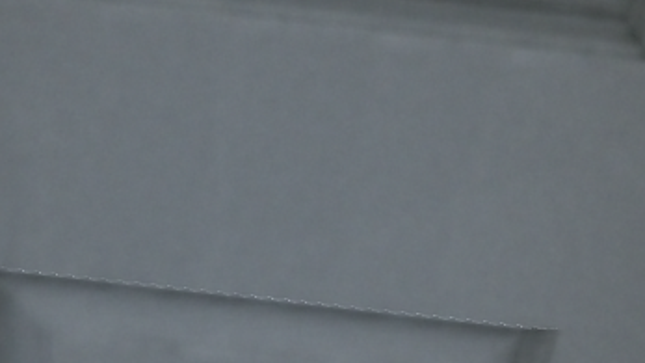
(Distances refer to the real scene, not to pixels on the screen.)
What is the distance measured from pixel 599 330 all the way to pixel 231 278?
183 mm

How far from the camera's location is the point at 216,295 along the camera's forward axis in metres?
0.896

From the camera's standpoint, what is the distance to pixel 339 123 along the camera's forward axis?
2.593 feet

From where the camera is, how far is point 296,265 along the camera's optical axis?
0.859 metres

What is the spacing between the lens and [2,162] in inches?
32.19

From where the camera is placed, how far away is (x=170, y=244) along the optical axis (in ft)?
2.799

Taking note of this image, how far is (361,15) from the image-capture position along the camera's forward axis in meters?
0.750

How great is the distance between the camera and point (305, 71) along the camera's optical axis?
76.9 cm

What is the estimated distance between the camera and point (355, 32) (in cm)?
75.2

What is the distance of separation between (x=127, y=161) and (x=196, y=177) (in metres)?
0.033

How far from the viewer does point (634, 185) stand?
2.656ft

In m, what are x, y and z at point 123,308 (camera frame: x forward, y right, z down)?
(0.899, -0.101, 0.064)

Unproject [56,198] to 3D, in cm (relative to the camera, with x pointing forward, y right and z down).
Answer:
(83.3, -12.5, 0.8)

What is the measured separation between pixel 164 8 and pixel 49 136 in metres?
0.096

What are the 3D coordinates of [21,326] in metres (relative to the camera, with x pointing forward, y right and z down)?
(0.913, -0.155, 0.075)
